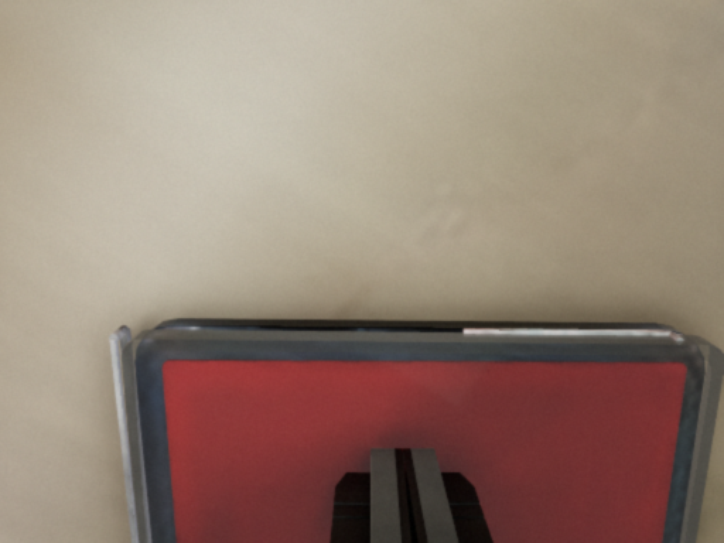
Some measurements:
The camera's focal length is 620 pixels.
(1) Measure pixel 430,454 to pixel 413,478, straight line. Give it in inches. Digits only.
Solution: 0.4
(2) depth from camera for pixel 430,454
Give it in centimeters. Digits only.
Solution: 12.6
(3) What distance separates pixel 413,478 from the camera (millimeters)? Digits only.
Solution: 118
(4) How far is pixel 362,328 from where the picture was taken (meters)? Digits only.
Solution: 0.133
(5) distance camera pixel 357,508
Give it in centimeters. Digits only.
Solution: 11.5
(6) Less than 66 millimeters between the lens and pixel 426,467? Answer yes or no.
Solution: No.
